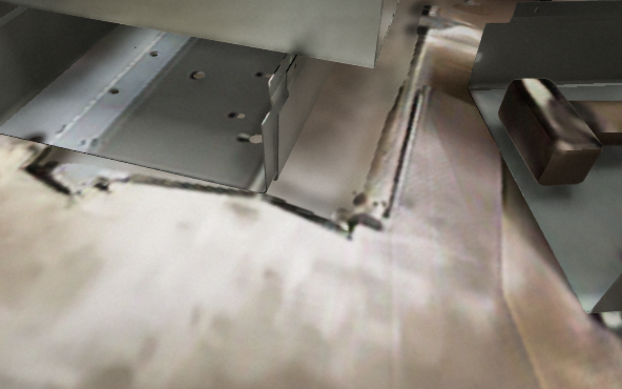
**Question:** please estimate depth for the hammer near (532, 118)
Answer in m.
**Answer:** 0.256

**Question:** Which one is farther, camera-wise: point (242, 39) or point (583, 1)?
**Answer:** point (583, 1)

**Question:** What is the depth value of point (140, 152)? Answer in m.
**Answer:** 0.279

